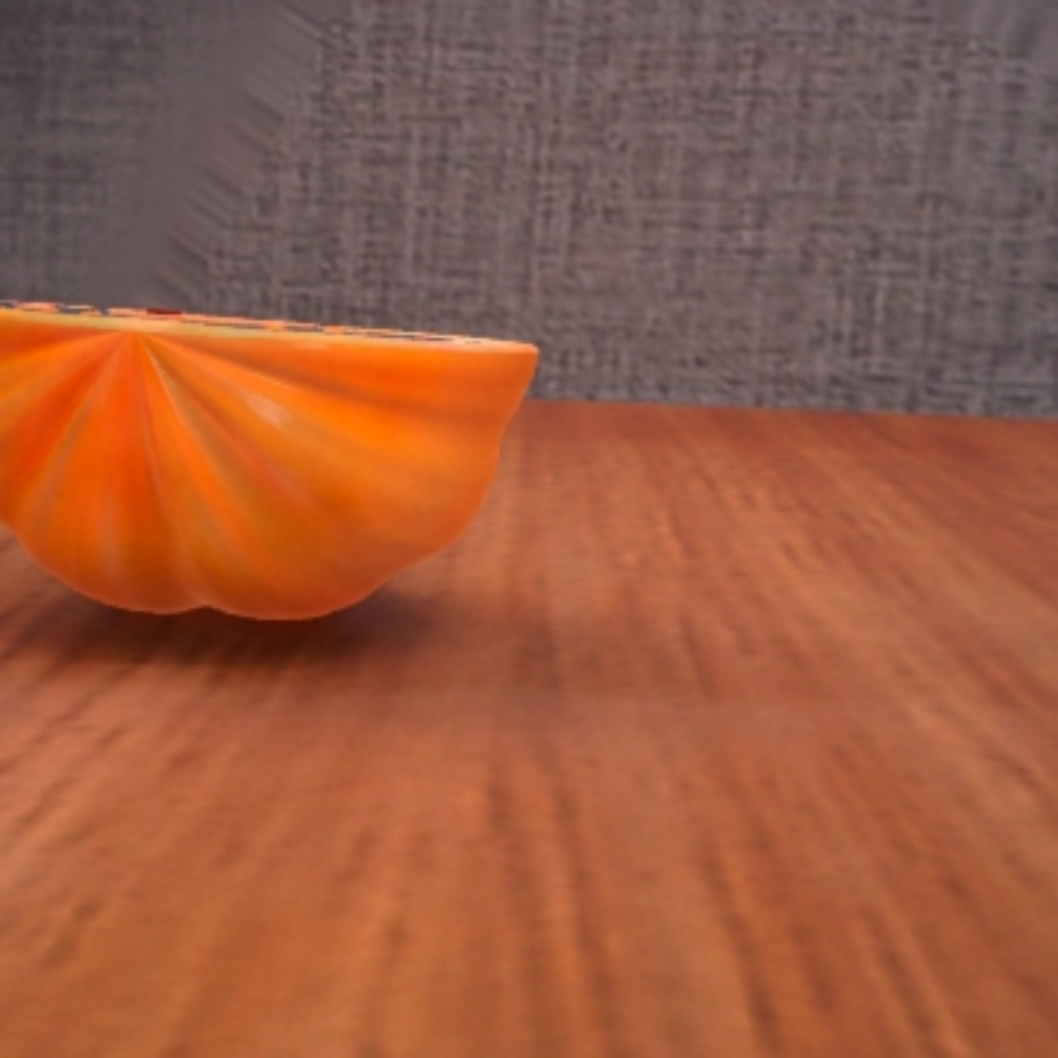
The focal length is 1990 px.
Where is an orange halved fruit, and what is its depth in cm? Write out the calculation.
Position in the image: (86, 474)
Edge pixels: (200, 605), (226, 317)
Apparent size = sqrt((226 - 200)^2 + (605 - 317)^2) = 289 px
Real size ≈ 2.8 cm
Distance = focal length * real size / apparent size = 1990 * 2.8 / 289 = 19.3 cm
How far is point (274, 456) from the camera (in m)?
0.18
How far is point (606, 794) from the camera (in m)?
0.15
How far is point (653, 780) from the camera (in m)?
0.16
